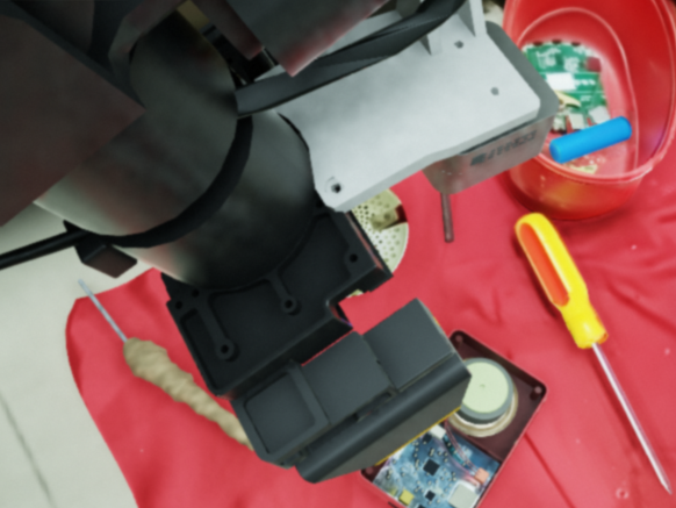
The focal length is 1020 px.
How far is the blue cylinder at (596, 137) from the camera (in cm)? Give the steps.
Actual size ≈ 5.8 cm
Edges: (550, 153), (630, 126)
Size in pixels = √((630 − 550)² + (153 − 126)²) = 84 px
Depth = focal length × actual size / size in pixels = 1020 × 5.8 / 84 = 70.4 cm
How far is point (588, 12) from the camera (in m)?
0.763
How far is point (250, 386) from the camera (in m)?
0.292
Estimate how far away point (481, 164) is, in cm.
30.5
